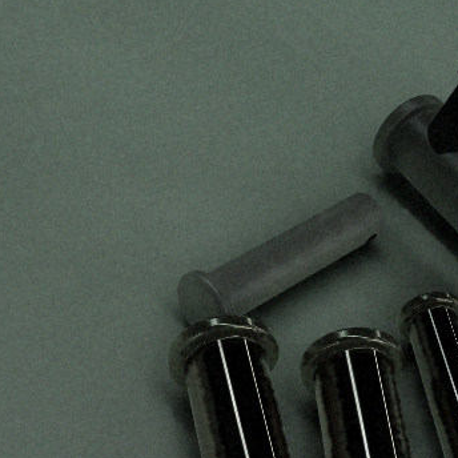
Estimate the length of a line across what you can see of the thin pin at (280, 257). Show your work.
Actual size ≈ 1.3 cm
Opposite edges: (271, 238), (293, 284)
Size in pixels = √((293 - 271)² + (284 - 238)²) = 51 px
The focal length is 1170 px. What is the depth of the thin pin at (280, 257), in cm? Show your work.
Depth = focal length · actual size / size in pixels = 1170 · 1.3 / 51 = 29.8 cm
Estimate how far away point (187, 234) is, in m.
0.323
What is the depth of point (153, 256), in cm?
31.5
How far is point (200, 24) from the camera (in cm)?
39.2
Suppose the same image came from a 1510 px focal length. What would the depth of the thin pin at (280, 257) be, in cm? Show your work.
Depth = focal length · actual size / size in pixels = 1510 · 1.3 / 51 = 38.5 cm
